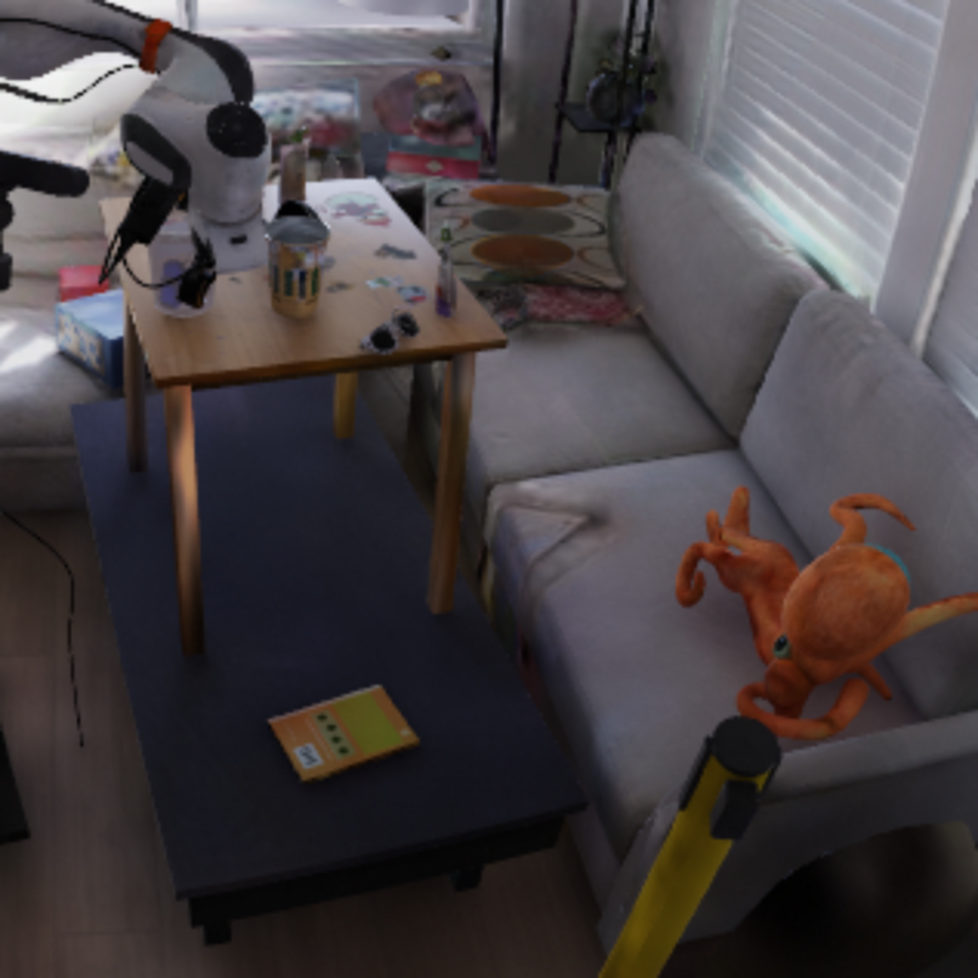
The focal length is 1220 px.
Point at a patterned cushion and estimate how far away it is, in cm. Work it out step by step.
Position in the image: (553, 226)
Opposite edges: (426, 228), (622, 235)
Apparent size = √((622 - 426)² + (235 - 228)²) = 196 px
Actual size ≈ 49.0 cm
Distance from the camera = focal length × actual size / apparent size = 1220 × 49.0 / 196 = 305.0 cm
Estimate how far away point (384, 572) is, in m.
2.10
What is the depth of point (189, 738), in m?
1.75
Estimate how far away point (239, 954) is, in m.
1.87
